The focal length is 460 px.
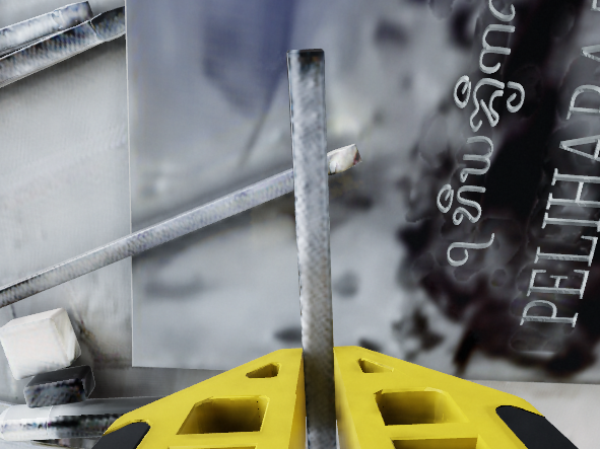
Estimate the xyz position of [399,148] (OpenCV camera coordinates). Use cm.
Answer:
(3.1, -2.4, 14.2)

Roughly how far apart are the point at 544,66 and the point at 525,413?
11.2cm

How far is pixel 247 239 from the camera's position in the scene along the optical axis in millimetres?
150

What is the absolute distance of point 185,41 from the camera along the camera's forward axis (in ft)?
0.438

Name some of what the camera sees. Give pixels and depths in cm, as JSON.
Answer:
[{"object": "small white block", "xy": [23, 339], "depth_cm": 16.7}, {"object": "dark rectangular block", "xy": [59, 386], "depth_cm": 17.1}, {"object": "long steel chisel", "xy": [228, 209], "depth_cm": 14.1}]

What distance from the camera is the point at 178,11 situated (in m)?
0.131

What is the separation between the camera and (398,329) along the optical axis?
0.158 m

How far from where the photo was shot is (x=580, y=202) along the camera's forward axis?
5.77 inches

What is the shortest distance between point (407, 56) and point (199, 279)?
96mm

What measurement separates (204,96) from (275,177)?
0.032 m

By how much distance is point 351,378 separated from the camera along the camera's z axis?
0.074m

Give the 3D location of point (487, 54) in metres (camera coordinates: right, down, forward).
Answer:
(0.055, -0.050, 0.134)

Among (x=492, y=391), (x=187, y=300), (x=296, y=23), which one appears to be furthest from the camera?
(x=187, y=300)

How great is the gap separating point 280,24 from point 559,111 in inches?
3.47

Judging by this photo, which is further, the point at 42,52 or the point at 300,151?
the point at 42,52

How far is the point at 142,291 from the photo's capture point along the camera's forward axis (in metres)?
0.155

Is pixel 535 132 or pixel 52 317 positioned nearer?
pixel 535 132

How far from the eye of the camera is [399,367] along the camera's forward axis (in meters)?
0.078
